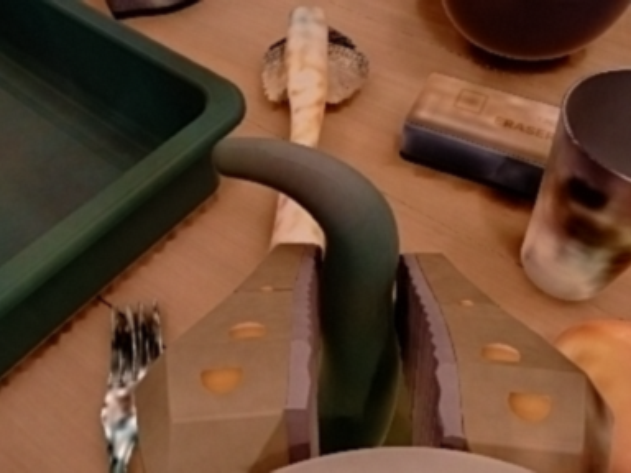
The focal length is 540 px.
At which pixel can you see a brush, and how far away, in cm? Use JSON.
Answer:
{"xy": [306, 78], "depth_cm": 35.2}

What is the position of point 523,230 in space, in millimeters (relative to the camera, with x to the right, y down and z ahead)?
(121, -3, 310)

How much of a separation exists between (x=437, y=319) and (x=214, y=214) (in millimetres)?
229

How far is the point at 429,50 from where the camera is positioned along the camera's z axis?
0.410m

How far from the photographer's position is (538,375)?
0.296ft

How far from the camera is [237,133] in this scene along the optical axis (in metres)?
0.364

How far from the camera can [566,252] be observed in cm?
24.8

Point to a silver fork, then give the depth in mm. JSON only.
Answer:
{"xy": [125, 440], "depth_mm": 243}

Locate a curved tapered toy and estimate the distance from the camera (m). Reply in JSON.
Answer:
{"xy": [345, 393], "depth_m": 0.181}

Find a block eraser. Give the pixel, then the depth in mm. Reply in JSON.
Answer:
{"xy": [480, 117], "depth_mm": 321}

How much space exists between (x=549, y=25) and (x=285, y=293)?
0.984 feet

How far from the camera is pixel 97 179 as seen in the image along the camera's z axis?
0.338 metres

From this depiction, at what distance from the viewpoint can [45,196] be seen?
33.1 cm

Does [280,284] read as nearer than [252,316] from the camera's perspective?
No

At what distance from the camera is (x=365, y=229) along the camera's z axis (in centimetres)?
14.4

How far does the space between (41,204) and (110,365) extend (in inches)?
4.67

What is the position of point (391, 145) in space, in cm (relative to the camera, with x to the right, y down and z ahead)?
(5.0, -6.0, 35.3)

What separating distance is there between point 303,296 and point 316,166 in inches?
1.41

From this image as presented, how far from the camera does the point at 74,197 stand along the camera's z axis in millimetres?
330

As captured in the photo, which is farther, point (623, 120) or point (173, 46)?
point (173, 46)

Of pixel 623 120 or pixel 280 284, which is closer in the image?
pixel 280 284
